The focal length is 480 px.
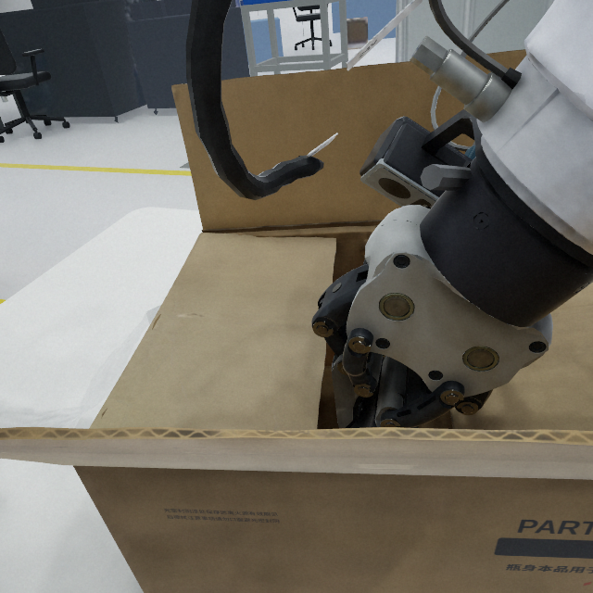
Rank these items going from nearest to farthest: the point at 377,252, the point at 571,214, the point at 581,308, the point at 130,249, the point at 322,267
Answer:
the point at 571,214 < the point at 377,252 < the point at 581,308 < the point at 322,267 < the point at 130,249

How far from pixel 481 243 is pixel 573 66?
0.172 feet

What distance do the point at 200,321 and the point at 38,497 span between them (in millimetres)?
236

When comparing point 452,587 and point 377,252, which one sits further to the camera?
point 452,587

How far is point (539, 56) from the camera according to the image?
128mm

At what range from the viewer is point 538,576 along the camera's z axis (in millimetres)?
256

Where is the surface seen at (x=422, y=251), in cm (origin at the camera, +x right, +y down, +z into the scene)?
(4.3, -1.6, 16.7)

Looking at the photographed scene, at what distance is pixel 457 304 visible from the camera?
17.3 cm

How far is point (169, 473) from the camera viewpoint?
23.2 cm

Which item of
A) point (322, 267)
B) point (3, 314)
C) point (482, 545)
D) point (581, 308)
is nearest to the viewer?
point (482, 545)

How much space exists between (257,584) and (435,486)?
14.2 centimetres

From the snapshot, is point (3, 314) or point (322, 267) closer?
point (322, 267)

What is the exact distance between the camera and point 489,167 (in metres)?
0.148

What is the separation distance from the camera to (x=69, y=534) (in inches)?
14.99

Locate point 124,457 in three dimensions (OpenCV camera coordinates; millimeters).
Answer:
(-57, 53, 160)

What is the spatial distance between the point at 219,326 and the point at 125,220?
2.002 ft

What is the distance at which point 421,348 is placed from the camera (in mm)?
189

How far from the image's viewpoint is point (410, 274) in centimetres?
17.1

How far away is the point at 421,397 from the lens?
206 millimetres

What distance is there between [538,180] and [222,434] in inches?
4.13

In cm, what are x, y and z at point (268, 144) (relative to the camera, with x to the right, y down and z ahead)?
(-2.3, -12.1, 38.5)

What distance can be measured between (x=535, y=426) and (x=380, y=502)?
85 millimetres
